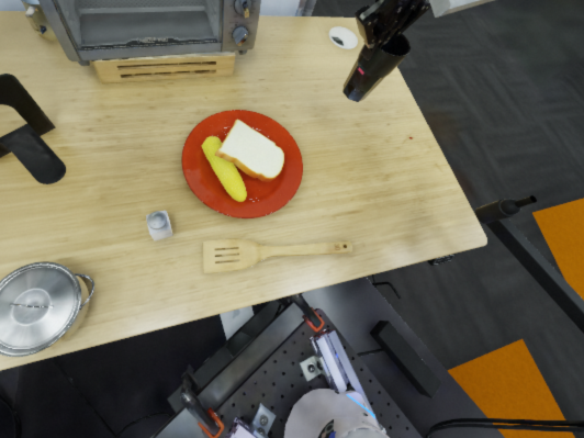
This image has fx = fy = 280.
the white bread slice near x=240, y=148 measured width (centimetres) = 13
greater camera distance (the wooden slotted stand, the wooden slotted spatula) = wooden slotted stand
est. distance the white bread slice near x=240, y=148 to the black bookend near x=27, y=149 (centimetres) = 41
